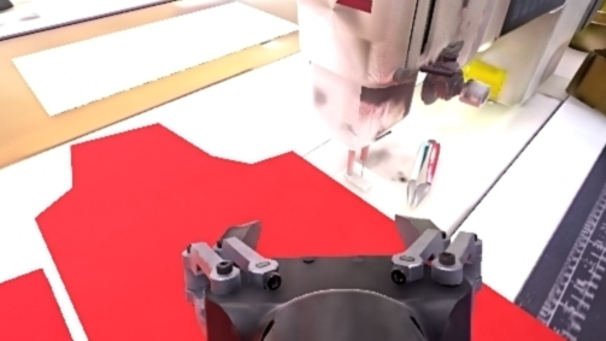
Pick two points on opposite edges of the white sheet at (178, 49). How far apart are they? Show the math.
Actual size ≈ 43.0 cm
Opposite edges: (31, 87), (289, 21)
Apparent size = √((289 − 31)² + (87 − 21)²) = 266 px
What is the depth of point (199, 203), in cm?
31.0
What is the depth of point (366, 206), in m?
0.31
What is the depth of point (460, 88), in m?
0.23
